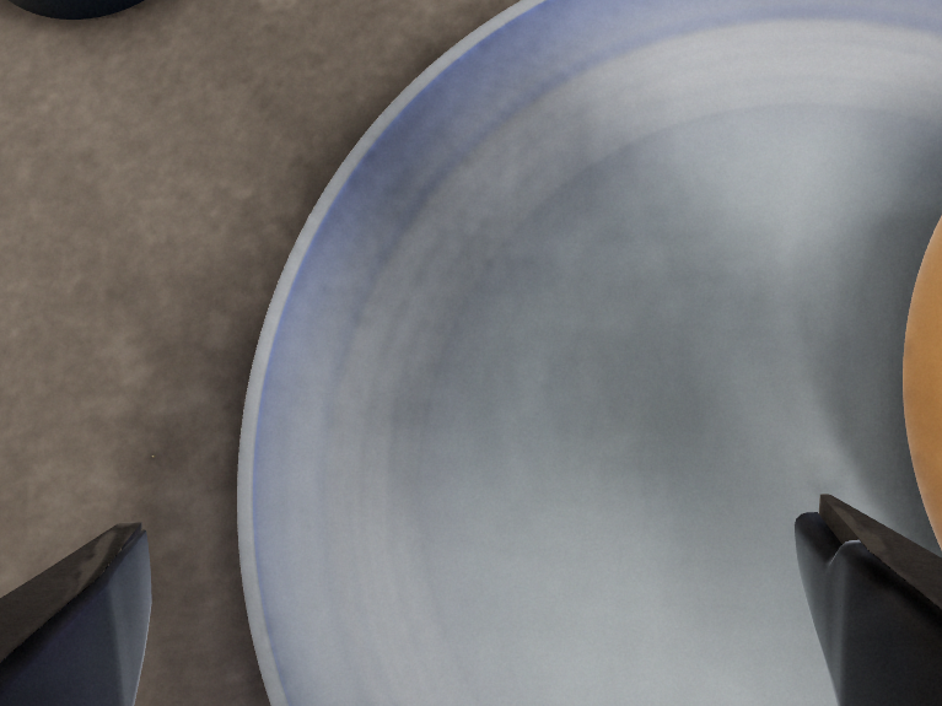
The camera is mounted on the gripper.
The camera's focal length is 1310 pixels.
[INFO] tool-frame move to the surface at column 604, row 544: right: 23 mm, then down: 48 mm, then forward: 79 mm
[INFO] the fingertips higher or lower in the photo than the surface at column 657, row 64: lower
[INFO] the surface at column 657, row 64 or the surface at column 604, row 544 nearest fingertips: the surface at column 604, row 544
